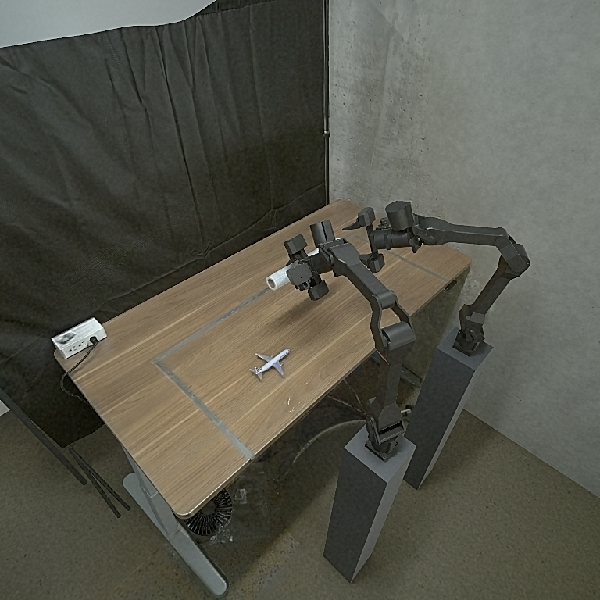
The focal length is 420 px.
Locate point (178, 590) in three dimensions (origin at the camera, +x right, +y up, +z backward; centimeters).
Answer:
(-46.7, -111.5, -160.1)

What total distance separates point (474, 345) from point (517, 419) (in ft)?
3.074

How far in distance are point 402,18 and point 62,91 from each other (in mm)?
1219

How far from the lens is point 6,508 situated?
1.803 meters

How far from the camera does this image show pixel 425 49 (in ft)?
5.052

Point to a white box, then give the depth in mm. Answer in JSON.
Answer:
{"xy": [89, 337], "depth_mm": 1339}

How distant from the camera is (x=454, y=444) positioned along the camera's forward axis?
2.092 m

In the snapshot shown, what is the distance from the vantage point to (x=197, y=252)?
5.243 ft

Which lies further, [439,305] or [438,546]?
[439,305]

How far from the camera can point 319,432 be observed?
2.119 meters

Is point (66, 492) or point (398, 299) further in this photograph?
point (66, 492)

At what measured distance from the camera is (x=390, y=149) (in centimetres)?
183.3

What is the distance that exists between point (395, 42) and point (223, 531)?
6.862 feet

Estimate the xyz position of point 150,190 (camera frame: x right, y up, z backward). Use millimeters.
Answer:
(-479, 351, -1334)

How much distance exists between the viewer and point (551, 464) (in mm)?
2005

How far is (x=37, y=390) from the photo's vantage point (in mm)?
1367

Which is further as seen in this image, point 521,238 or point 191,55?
point 521,238

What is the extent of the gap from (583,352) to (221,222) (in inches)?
59.70
